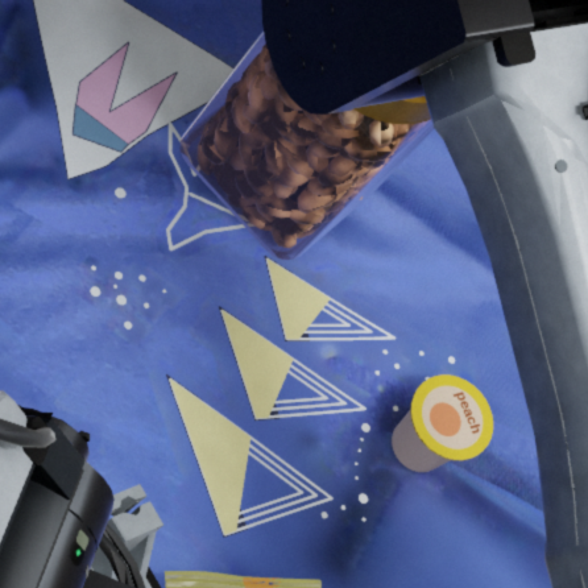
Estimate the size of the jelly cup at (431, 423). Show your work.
Physical size ≈ 4.6 cm
Edges: (392, 435), (488, 406)
Size in the image = √((488 - 392)² + (435 - 406)²) = 100 px
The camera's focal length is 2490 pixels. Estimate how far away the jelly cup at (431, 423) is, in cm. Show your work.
Distance from the camera = focal length · physical size / size in the image = 2490 · 4.6 / 100 = 114.5 cm
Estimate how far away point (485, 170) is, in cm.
80.3
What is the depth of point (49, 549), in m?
0.716
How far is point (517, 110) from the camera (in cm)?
78.1
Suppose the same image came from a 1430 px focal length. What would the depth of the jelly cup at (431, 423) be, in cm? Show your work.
Distance from the camera = focal length · physical size / size in the image = 1430 · 4.6 / 100 = 65.8 cm
